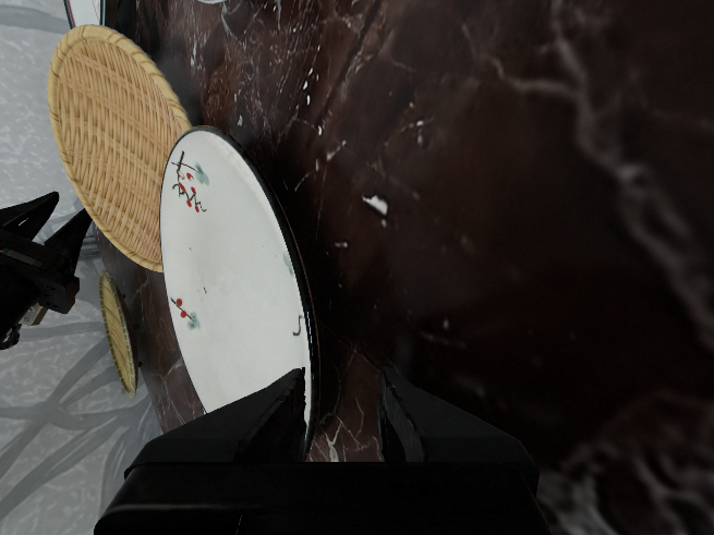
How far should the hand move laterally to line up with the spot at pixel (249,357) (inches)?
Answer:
2.3 left
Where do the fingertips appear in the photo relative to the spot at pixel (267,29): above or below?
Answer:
below
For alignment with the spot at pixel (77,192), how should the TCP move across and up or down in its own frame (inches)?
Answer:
9.2 left and 1.8 up
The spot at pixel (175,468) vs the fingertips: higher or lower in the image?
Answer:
lower
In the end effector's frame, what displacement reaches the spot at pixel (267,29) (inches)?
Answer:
1.4 left, 5.4 up and 2.9 forward
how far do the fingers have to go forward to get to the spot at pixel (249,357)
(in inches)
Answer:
3.2
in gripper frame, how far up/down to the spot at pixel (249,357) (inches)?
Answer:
1.4 down
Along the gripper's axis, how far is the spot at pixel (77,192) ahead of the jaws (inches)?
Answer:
8.4
